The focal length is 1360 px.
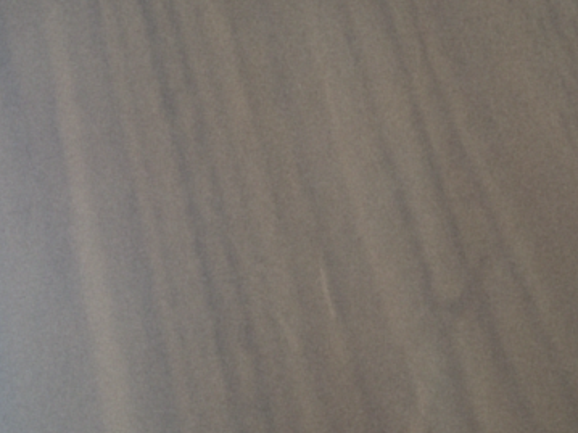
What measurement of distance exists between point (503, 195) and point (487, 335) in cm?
2.8

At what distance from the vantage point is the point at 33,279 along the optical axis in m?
0.23

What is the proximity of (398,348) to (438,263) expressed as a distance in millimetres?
18

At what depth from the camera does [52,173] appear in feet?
0.79

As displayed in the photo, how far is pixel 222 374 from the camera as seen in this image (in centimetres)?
22.6

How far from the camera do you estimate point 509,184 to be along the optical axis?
0.25m

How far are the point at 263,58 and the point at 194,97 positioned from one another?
0.02 meters

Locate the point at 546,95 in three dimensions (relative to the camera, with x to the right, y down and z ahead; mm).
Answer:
(49, -23, 260)

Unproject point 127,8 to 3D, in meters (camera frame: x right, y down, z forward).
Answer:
(-0.031, -0.040, 0.260)

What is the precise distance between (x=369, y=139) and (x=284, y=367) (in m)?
0.05

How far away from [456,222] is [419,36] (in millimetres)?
41

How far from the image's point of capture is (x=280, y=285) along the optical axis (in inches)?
9.24

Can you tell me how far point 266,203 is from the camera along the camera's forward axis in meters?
0.24

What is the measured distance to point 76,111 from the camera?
24.8 centimetres

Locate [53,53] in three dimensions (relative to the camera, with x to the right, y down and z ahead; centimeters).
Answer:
(-4.3, -3.0, 25.3)

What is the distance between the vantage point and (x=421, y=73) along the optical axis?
0.26m

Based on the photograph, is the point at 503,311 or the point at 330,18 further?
the point at 330,18

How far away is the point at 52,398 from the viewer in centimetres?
22.1

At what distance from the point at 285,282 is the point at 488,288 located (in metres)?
0.04
